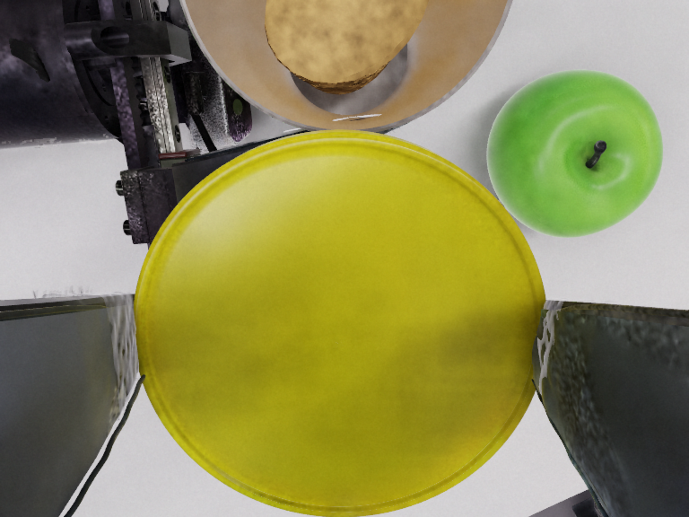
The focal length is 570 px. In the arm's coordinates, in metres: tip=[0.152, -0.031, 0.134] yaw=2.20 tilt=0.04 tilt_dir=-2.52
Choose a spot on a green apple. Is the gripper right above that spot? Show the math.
Green apple: pixel (599, 160)
Where the gripper would land: (342, 175)
Gap right in the picture ≈ 0.117 m
Gap up in the picture ≈ 0.014 m
Picture right, in the arm's axes = (cos(yaw), sin(yaw)) = (cos(2.20), sin(2.20)) = (-0.589, 0.808)
Picture up, in the arm's axes = (-sin(yaw), cos(yaw)) = (-0.808, -0.589)
Move = gap right × picture right + gap up × picture up = 0.117 × (-0.589, 0.808) + 0.014 × (-0.808, -0.589) = (-0.080, 0.086) m
Goal = tip + move = (0.152, -0.031) + (-0.080, 0.086) = (0.072, 0.055) m
Distance to move = √((-0.080)² + 0.086²) = 0.117 m
Lined up (within 0.02 m)? 0.117 ≥ 0.02, so no
